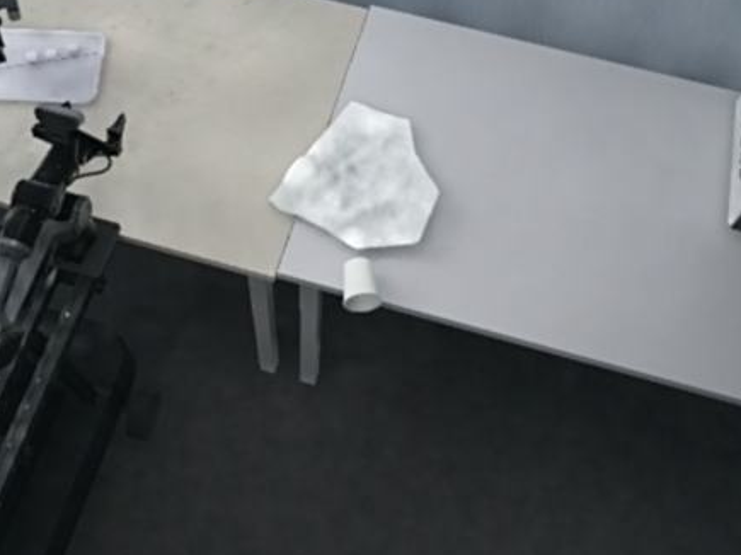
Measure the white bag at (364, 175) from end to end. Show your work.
Physical span ~ 26.5 cm
Edge pixels: (311, 148), (432, 209)
Apparent span = sqrt((432 - 311)**2 + (209 - 148)**2) = 136 px
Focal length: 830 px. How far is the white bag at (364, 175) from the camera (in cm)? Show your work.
Depth = focal length * physical span / apparent span = 830 * 26.5 / 136 = 161.7 cm
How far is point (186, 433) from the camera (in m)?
2.206
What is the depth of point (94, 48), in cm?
181.2
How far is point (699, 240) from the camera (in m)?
1.636
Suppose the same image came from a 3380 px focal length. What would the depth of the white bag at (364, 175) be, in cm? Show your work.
Depth = focal length * physical span / apparent span = 3380 * 26.5 / 136 = 658.6 cm
